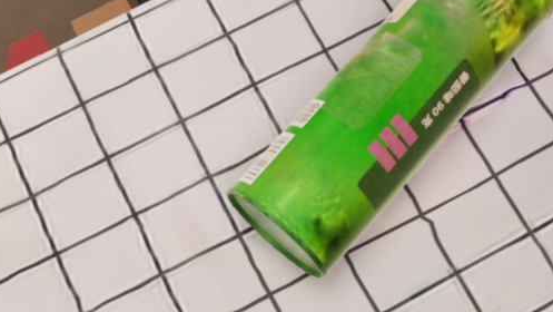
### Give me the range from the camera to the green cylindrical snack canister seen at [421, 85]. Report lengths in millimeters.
441

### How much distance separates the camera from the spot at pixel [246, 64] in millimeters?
524

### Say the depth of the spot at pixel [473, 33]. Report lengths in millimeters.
450

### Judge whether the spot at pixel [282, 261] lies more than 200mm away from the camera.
yes

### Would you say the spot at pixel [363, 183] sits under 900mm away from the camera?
yes

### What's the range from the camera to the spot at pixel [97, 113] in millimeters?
521

